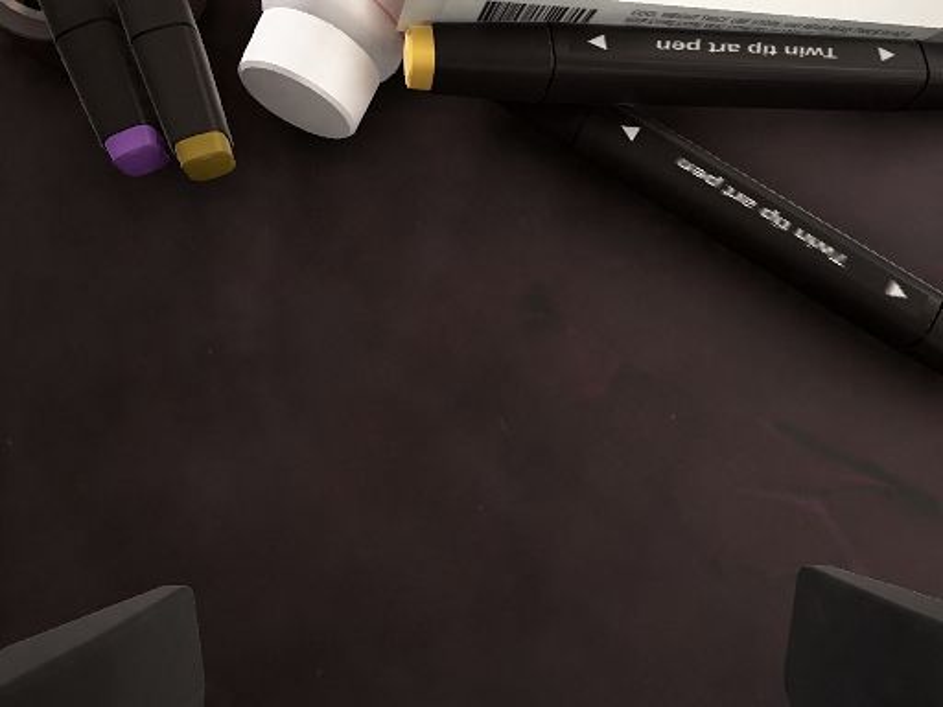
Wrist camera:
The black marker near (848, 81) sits 6.1 inches from the gripper's fingertips.
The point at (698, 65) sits 5.2 inches from the gripper's fingertips.
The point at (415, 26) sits 4.9 inches from the gripper's fingertips.
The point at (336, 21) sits 5.2 inches from the gripper's fingertips.
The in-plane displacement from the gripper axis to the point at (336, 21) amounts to 1.2 inches to the left and 2.9 inches up.
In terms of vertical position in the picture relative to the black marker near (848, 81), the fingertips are further down.
